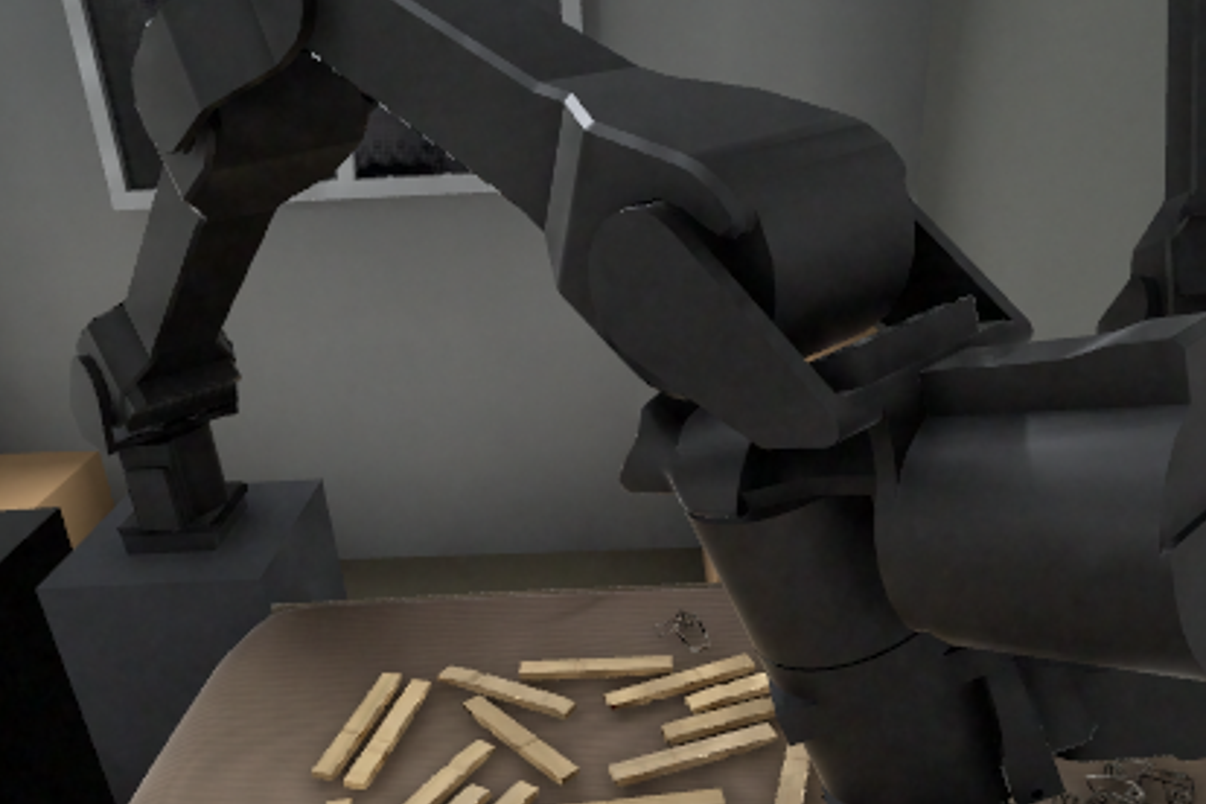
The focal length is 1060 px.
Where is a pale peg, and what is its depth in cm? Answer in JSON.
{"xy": [656, 686], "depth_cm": 49.7}
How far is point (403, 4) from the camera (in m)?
0.293
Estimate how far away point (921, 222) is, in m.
0.257
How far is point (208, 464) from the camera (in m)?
0.667
